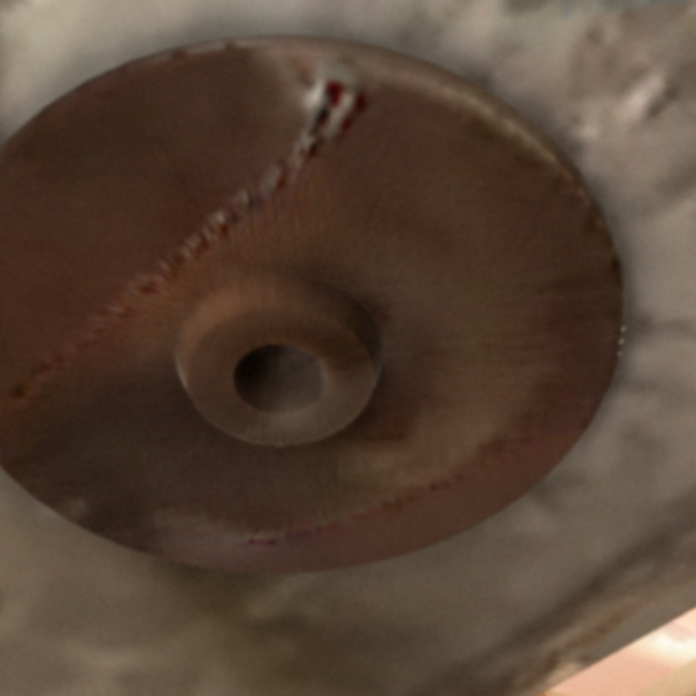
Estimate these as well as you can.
Please tell me whether point (208, 576) or the reddish-brown round disc at (121, 301) is farther from the camera.
Point (208, 576).
Estimate the camera's range to point (523, 334). No need to be exact.
12 cm.
Farther one, point (82, 685) or point (376, 234)?
Point (82, 685).
Depth estimate for point (636, 128), please. No need to be exact.
11 cm.
From the viewpoint of this shot, is point (625, 388) under 6 cm away? Answer yes or no.
No.
Give me the depth of point (458, 307). No need to be exact.
12 cm.
Please estimate how far point (636, 128) lies from point (208, 576). No need to be exact.
7 cm.
